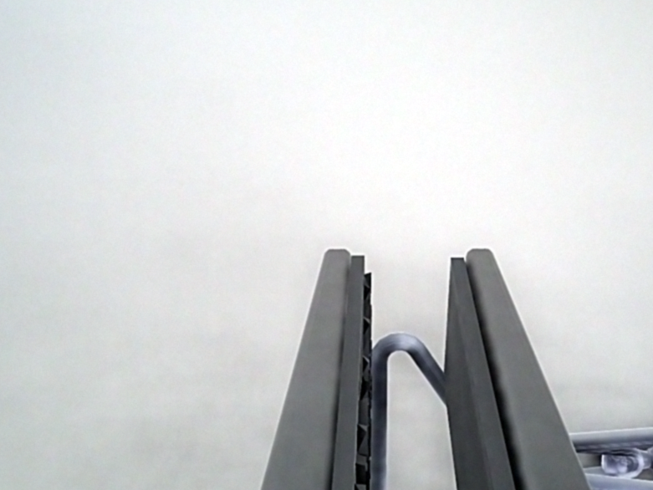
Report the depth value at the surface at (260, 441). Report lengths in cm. around 15.1 cm
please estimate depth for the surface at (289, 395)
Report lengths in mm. around 70 mm
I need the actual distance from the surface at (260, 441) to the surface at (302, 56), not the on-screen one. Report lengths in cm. around 8.6 cm
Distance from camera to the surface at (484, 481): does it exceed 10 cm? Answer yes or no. no
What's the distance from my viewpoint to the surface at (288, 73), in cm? around 13.5 cm
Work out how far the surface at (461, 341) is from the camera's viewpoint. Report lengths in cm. around 8.2 cm
